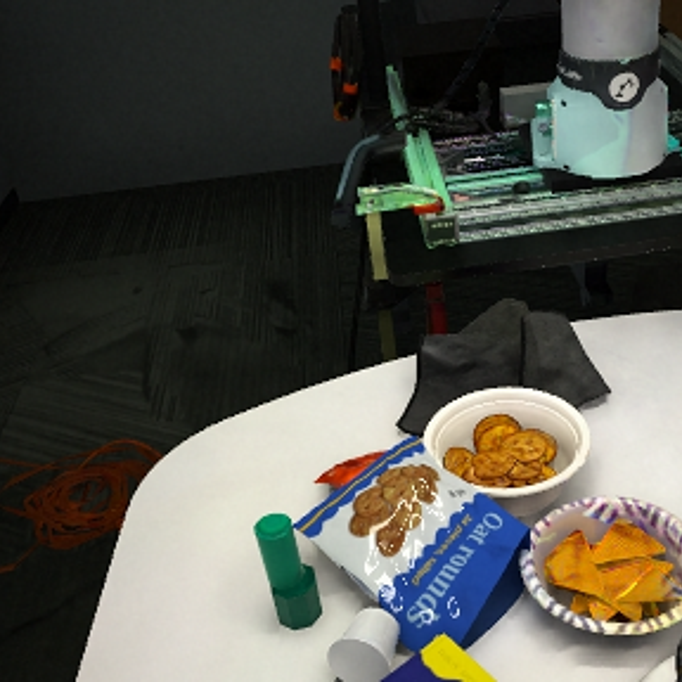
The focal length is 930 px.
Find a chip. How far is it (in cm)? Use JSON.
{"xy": [571, 562], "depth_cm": 77.0}
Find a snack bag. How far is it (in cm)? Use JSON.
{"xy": [401, 531], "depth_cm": 78.3}
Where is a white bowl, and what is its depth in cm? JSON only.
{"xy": [536, 408], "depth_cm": 91.2}
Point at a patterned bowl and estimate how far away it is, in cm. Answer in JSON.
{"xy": [664, 522], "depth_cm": 78.9}
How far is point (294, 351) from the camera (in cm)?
246.7
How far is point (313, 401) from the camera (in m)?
1.032
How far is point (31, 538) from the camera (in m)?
1.947
